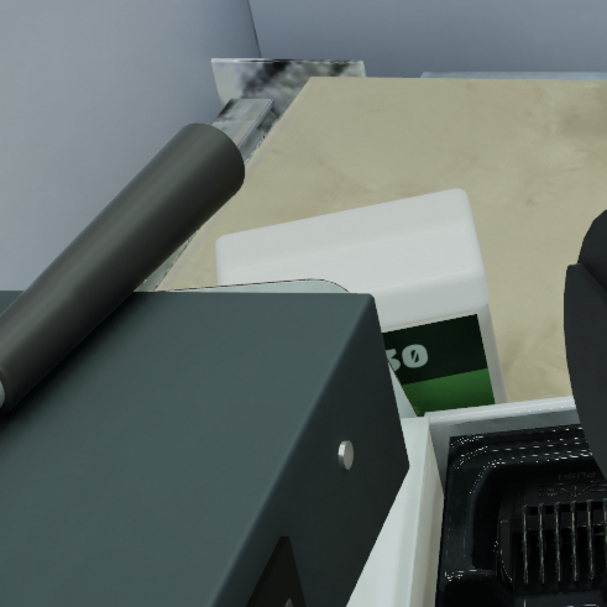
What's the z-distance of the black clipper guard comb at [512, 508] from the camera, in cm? 92.9
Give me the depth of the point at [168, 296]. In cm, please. 56.5
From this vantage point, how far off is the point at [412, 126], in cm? 123.9
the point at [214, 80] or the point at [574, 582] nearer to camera point at [574, 582]
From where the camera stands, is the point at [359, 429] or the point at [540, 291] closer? point at [359, 429]
